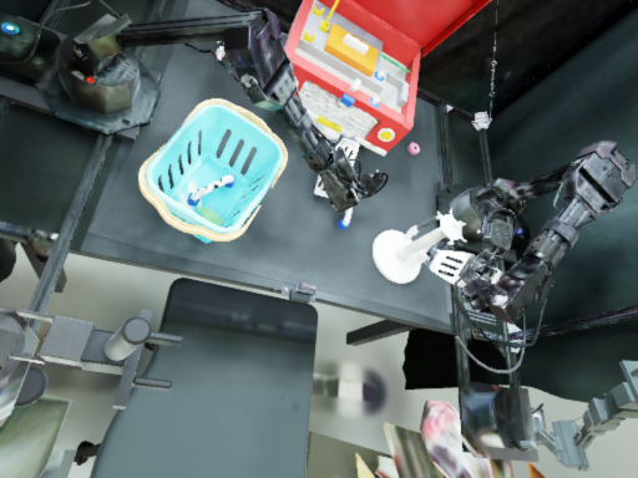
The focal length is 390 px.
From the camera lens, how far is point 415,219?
1045 millimetres

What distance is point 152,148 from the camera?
787 millimetres

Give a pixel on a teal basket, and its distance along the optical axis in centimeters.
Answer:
[239, 122], 76.1 centimeters

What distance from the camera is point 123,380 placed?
39.1 cm

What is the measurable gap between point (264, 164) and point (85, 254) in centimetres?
36.8

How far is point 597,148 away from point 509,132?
0.61 m

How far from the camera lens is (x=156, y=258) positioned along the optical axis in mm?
711

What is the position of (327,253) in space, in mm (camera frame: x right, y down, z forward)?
(18, 32, 879)

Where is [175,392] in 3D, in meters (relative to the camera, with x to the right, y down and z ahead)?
(-0.302, 0.323, 0.817)

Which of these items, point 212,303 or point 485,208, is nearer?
point 212,303

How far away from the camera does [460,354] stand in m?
0.92

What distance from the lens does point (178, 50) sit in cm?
90.7

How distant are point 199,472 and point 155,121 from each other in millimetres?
722

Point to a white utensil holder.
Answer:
(386, 245)

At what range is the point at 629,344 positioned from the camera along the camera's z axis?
2.636 feet

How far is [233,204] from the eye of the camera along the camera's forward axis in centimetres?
81.7

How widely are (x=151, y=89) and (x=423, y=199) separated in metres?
0.73

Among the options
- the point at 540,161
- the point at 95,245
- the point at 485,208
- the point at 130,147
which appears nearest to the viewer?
the point at 95,245

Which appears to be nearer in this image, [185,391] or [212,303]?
[185,391]

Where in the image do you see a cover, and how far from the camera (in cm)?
(337,44), 84.4 cm
